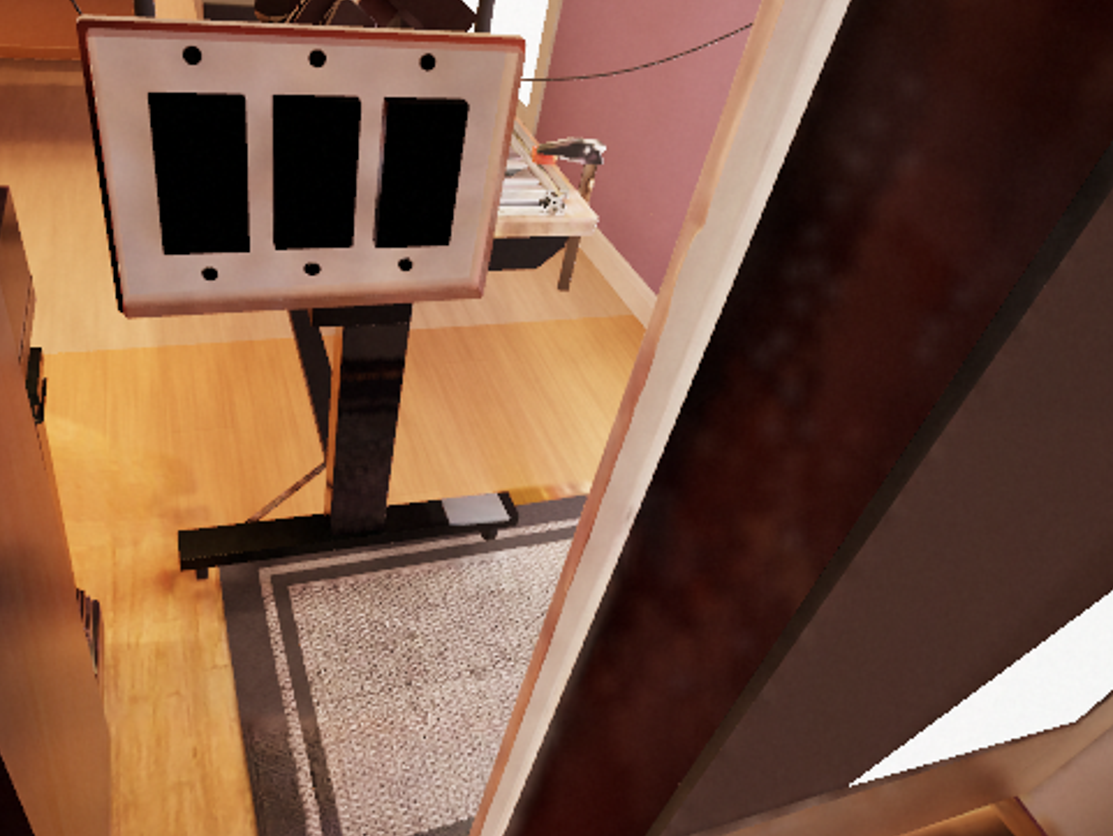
[request] Need the switch plate at (214, 204)'s length. In millimeters, please.
[reply] 174 mm.
[request] Edge to edge, how wide is the switch plate at (214, 204) in millimeters?
[reply] 124 mm.
